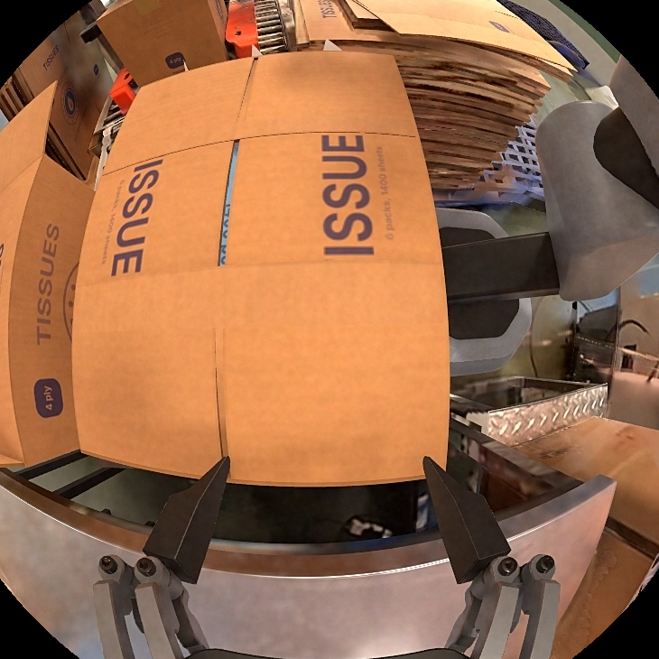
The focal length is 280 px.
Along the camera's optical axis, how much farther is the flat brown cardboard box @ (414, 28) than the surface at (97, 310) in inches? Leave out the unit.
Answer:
5.2
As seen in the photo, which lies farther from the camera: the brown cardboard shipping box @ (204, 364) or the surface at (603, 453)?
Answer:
surface at (603, 453)
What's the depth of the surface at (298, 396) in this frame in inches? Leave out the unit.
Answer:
5.8
